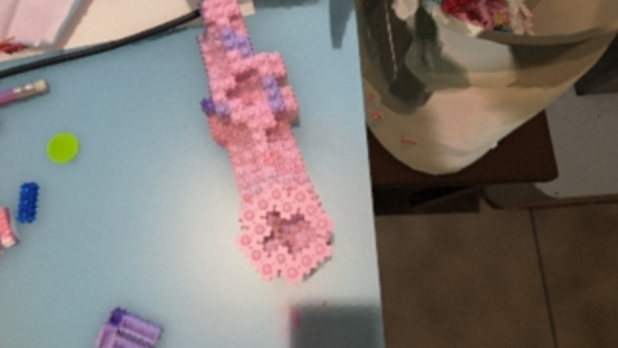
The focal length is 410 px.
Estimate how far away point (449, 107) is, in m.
0.334
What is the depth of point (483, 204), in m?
0.976
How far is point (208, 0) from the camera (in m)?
0.244
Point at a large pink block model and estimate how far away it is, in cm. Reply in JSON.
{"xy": [249, 100], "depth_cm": 22.6}
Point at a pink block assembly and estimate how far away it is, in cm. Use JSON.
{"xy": [250, 240], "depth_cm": 17.1}
